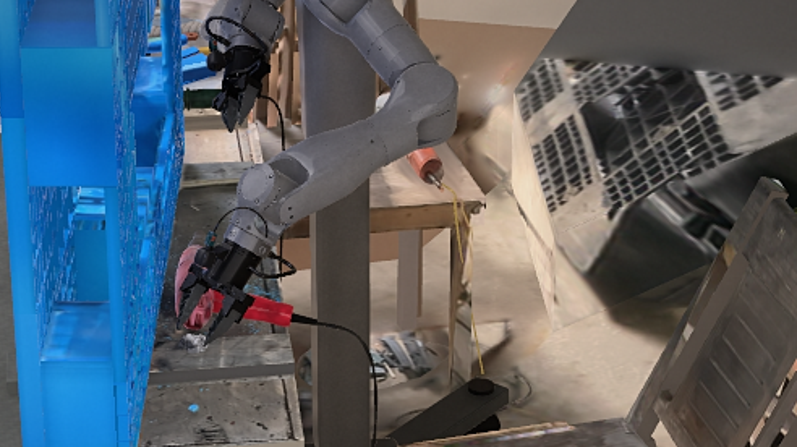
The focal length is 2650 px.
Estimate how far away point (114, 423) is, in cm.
381.2
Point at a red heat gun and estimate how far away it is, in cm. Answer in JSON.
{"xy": [268, 308], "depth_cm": 429.9}
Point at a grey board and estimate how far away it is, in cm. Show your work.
Position in the image: (203, 365)
Endpoints: (150, 363), (293, 353)
Apparent span = sqrt((293 - 150)^2 + (363 - 353)^2) = 143 px
Physical span ≈ 22.5 cm
Distance = focal length * physical span / apparent span = 2650 * 22.5 / 143 = 417.0 cm
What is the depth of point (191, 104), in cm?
500.1
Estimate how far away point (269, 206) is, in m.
4.155
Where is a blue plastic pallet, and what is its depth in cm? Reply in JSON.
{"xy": [86, 310], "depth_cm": 390.9}
